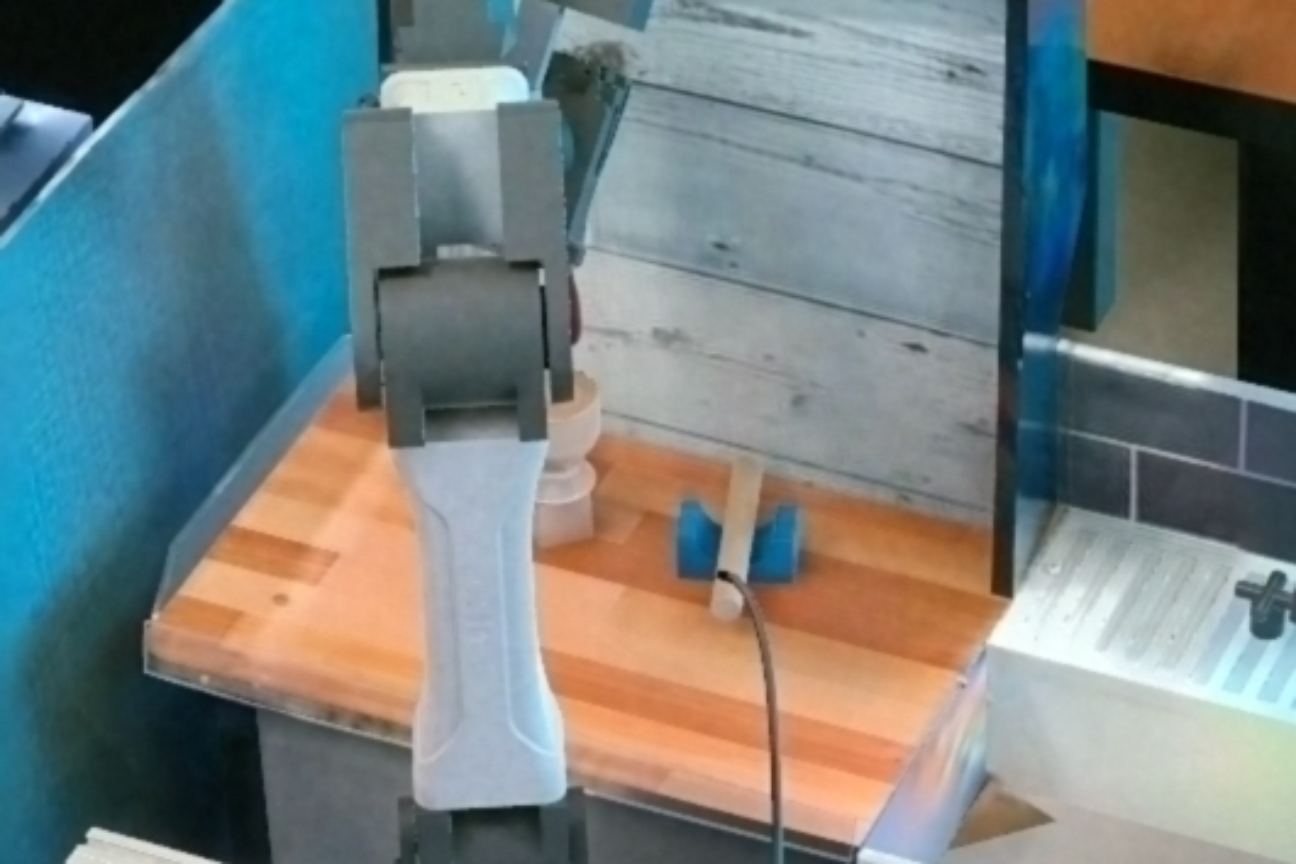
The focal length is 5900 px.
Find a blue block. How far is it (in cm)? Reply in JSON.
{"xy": [772, 547], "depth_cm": 296.9}
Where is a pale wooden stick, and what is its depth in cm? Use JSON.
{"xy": [740, 538], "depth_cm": 297.2}
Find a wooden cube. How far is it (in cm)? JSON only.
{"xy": [579, 521], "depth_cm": 300.5}
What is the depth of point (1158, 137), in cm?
421.3
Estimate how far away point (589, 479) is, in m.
2.995
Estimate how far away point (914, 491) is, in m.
3.019
